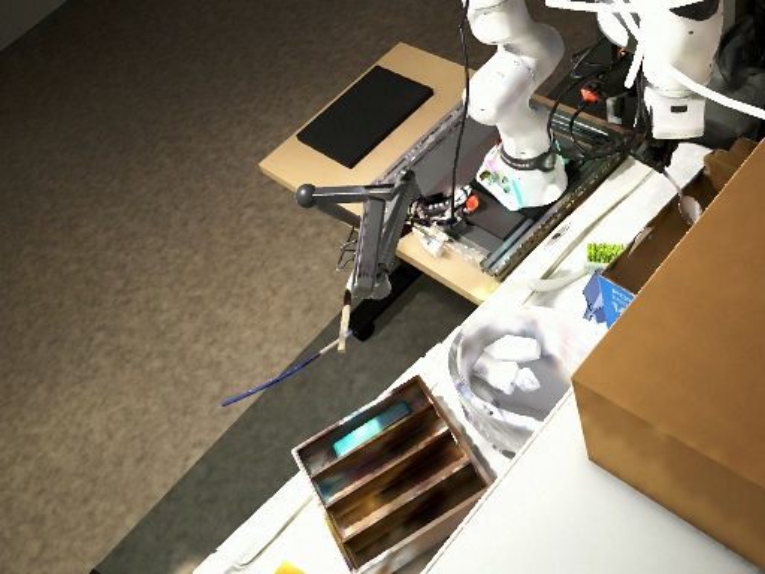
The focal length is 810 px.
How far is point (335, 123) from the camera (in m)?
2.310
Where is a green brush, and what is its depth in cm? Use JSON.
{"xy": [596, 260], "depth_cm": 159.5}
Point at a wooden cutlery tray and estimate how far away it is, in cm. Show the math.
Pixel: (374, 504)
Edges: (325, 520), (463, 438)
Span in pixels = √((463 - 325)² + (520 - 438)²) = 161 px
True span ≈ 27.5 cm
Depth = focal length × true span / span in pixels = 810 × 27.5 / 161 = 138.4 cm
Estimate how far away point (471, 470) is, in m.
1.398
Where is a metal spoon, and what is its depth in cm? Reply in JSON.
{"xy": [688, 204], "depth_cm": 127.4}
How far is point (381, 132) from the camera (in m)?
2.228
